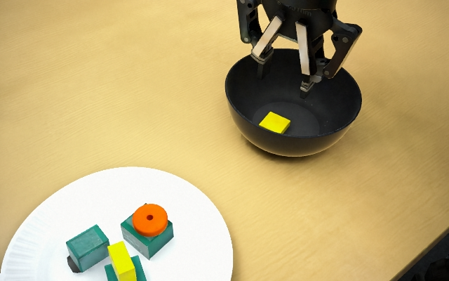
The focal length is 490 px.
[request] How wide do my fingers need to spread to hold the orange disc?
[reply] 36 millimeters.
[request] Estimate the distance from the camera to the green block located at x=92, y=239.
[reply] 485 millimeters.
[request] Straight-line distance, the orange disc located at x=147, y=212 to the green block located at x=92, y=239?
[reply] 60 millimeters.
